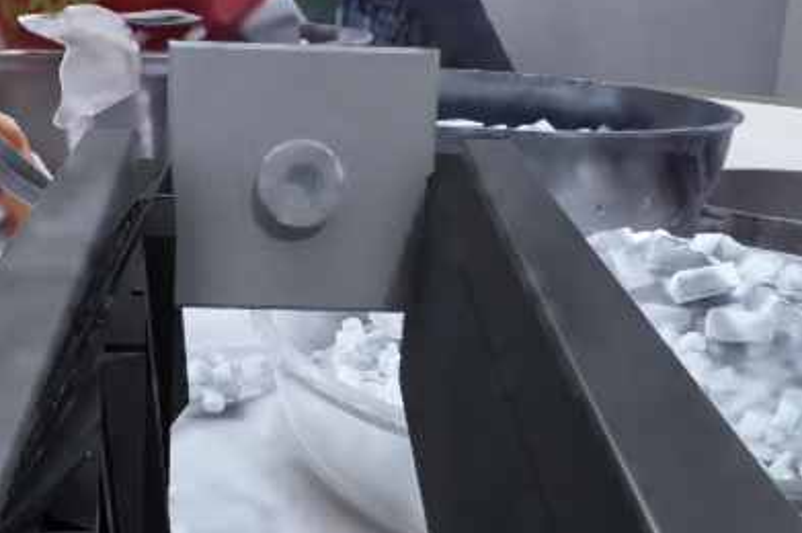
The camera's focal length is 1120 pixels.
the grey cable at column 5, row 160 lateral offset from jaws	left 8.1 centimetres
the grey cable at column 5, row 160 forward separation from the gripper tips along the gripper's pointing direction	23.6 centimetres
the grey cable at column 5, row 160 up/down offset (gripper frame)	down 7.3 centimetres
